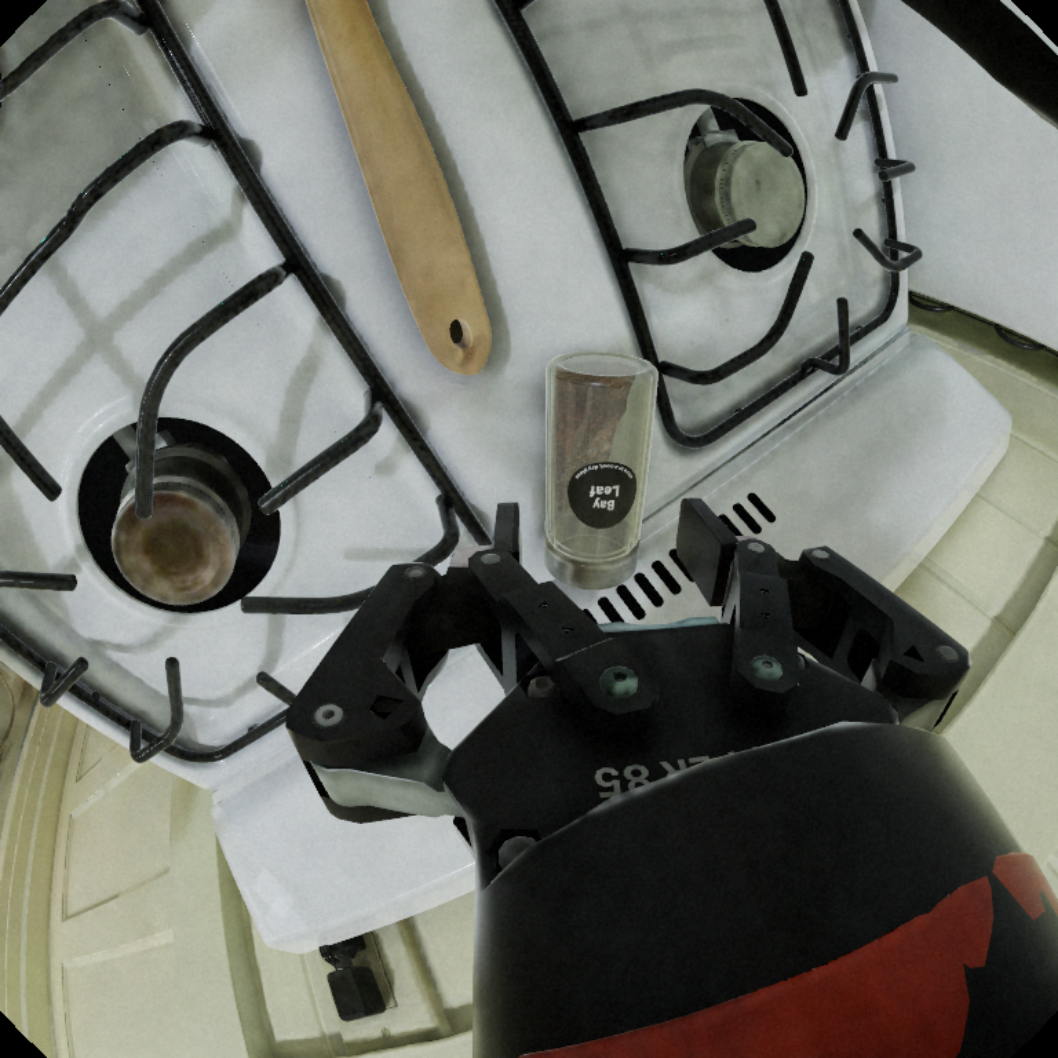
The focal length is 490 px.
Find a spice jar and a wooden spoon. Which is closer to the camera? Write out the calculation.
Spice jar: at (587, 420), depth ~ 16.9 cm
Wooden spoon: at (424, 200), depth ~ 12.8 cm
Depths: 12.8 < 16.9
Closer: wooden spoon
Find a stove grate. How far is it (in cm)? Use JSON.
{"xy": [287, 243], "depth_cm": 12.7}
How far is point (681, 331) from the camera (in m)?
0.236
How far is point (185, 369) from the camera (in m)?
0.153
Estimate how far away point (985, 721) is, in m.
0.156
